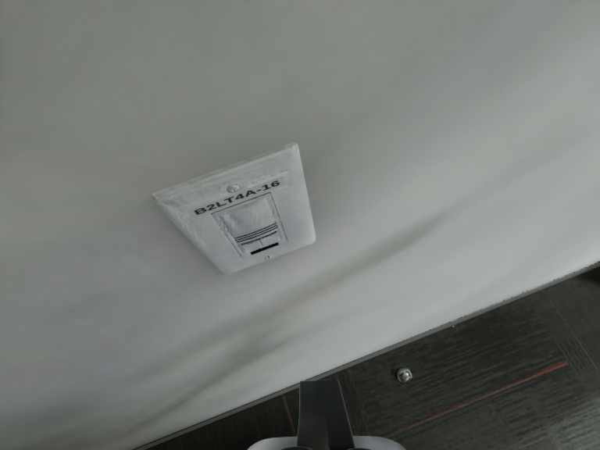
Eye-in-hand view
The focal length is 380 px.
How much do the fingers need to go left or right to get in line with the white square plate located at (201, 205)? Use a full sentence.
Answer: Laterally, the white square plate located at (201, 205) lies away from the gripper tips by 2.2 inches left.
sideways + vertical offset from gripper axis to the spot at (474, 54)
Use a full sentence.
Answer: Before approaching the spot at (474, 54), the arm must first move 3.0 inches right and 5.4 inches up.
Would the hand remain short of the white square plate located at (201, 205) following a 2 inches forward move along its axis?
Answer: yes
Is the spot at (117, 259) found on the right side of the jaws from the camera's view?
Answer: no
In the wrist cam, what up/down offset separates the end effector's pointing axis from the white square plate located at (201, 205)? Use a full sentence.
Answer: The tool-frame vertical offset from the gripper line to the white square plate located at (201, 205) comes out to 2.6 inches up.
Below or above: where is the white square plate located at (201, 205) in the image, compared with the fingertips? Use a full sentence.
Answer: In the image, the white square plate located at (201, 205) is above the fingertips.
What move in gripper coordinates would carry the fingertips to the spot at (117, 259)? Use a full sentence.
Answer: In the tool frame, the offset from the fingertips to the spot at (117, 259) is 4.4 inches left, 1.4 inches up and 4.3 inches forward.
